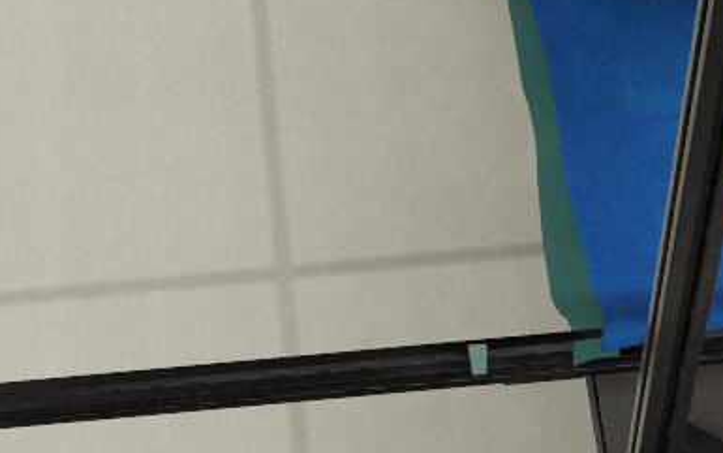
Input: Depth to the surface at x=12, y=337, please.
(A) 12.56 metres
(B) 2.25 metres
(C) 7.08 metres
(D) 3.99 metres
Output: B
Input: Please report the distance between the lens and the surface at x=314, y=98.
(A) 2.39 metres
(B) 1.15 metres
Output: A
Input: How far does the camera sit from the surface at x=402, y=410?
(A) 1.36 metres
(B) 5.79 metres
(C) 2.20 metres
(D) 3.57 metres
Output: C
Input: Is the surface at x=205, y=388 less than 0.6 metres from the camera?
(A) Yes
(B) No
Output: B
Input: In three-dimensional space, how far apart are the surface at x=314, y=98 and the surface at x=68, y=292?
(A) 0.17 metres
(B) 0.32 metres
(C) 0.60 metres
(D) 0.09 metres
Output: B
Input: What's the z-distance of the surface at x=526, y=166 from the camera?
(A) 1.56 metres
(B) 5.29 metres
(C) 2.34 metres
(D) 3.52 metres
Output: C
